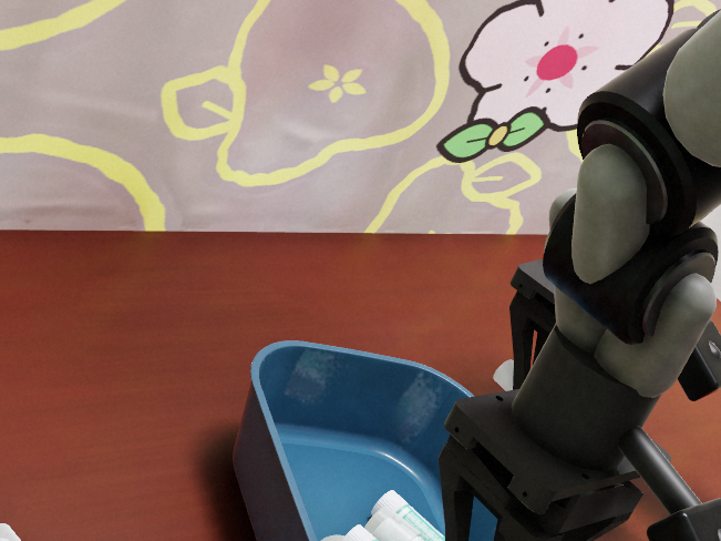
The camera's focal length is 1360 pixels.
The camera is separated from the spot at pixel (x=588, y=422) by 0.59 m.
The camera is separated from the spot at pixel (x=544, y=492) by 0.57 m.
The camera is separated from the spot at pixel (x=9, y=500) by 0.67 m.
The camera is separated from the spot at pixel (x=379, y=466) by 0.83 m.
